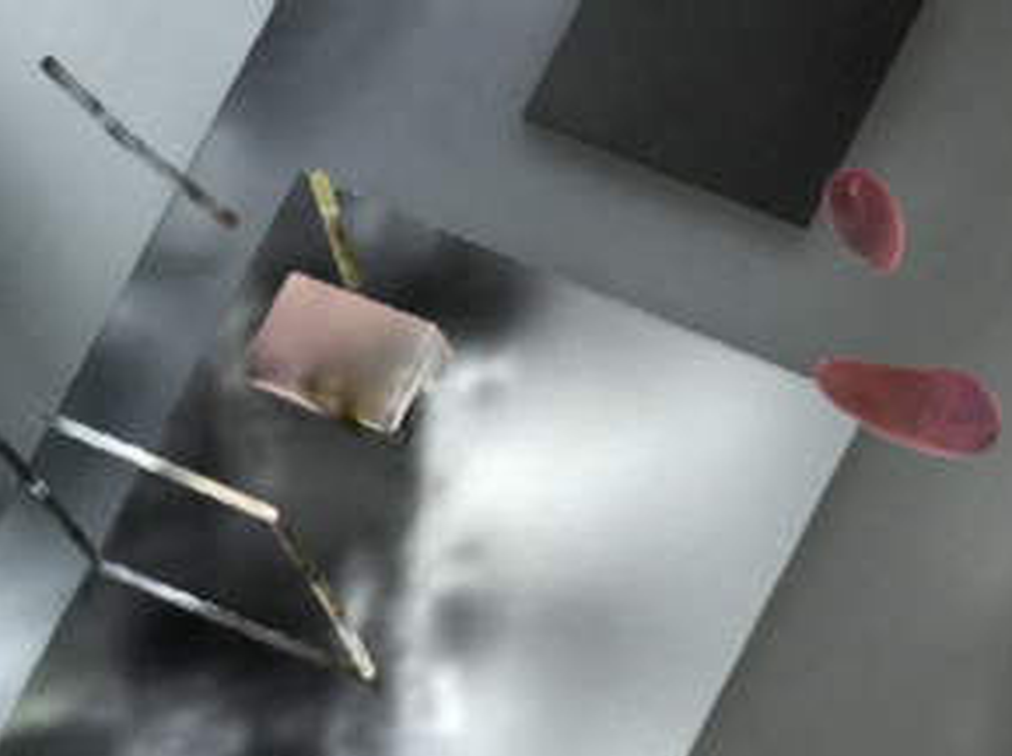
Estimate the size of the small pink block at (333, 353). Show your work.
True span ≈ 4.0 cm
Endpoints: (263, 324), (433, 395)
Span in the image = √((433 − 263)² + (395 − 324)²) = 184 px
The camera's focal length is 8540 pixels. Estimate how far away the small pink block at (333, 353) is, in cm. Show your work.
Depth = focal length × true span ÷ span in the image = 8540 × 4.0 ÷ 184 = 185.7 cm
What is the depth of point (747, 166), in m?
1.832
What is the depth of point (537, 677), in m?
1.809
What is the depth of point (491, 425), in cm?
183.1
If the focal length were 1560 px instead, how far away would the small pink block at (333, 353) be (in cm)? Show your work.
Depth = focal length × true span ÷ span in the image = 1560 × 4.0 ÷ 184 = 33.9 cm
